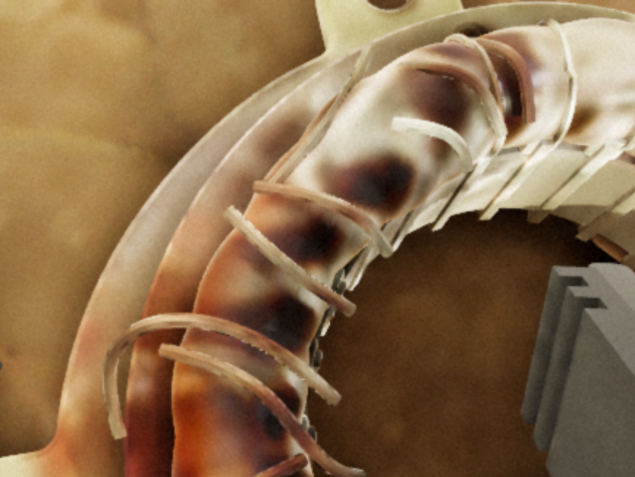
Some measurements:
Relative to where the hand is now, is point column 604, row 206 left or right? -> Right
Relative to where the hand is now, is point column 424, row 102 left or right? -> Right
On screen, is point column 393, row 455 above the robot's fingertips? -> No
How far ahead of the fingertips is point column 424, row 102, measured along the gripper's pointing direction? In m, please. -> About 0.010 m
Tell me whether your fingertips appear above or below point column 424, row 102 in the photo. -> Below
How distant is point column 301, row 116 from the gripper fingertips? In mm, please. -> About 26 mm
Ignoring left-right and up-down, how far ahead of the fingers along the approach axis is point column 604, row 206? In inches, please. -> About 1.0 in
